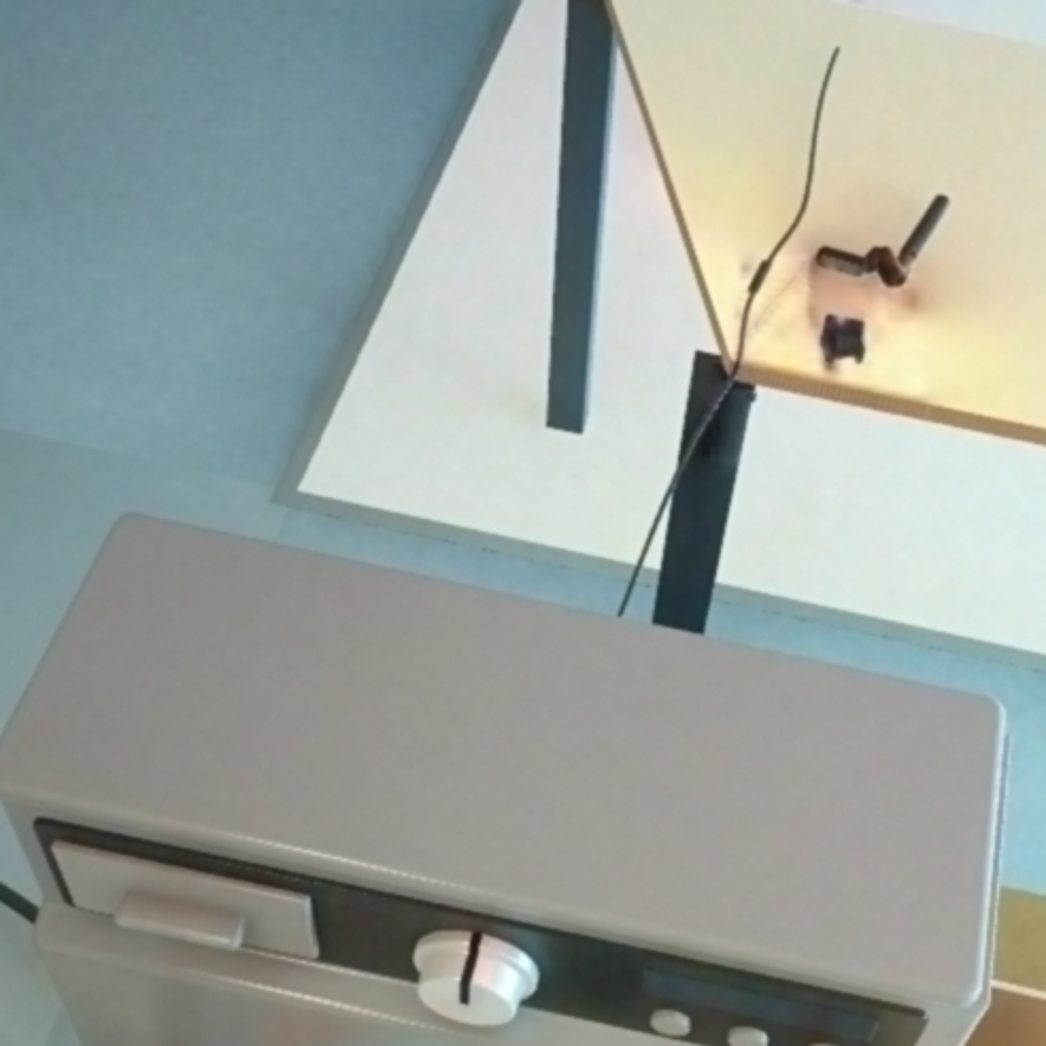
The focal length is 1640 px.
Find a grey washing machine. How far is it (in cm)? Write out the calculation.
Location: (802, 817)
Opposite edges: (15, 833), (966, 1039)
Apparent size = sqrt((966 - 15)**2 + (1039 - 833)**2) = 973 px
Actual size ~ 37.7 cm
Distance from the camera = focal length * actual size / apparent size = 1640 * 37.7 / 973 = 63.5 cm
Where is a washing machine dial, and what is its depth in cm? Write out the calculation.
Location: (481, 974)
Opposite edges: (412, 958), (529, 997)
Apparent size = sqrt((529 - 412)**2 + (997 - 958)**2) = 123 px
Actual size ~ 4.9 cm
Distance from the camera = focal length * actual size / apparent size = 1640 * 4.9 / 123 = 65.3 cm
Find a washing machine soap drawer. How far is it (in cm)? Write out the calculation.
Location: (254, 919)
Opposite edges: (63, 877), (314, 932)
Apparent size = sqrt((314 - 63)**2 + (932 - 877)**2) = 257 px
Actual size ~ 10.2 cm
Distance from the camera = focal length * actual size / apparent size = 1640 * 10.2 / 257 = 65.1 cm
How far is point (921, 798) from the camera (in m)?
0.655
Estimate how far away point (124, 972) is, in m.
0.687
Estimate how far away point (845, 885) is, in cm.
62.8
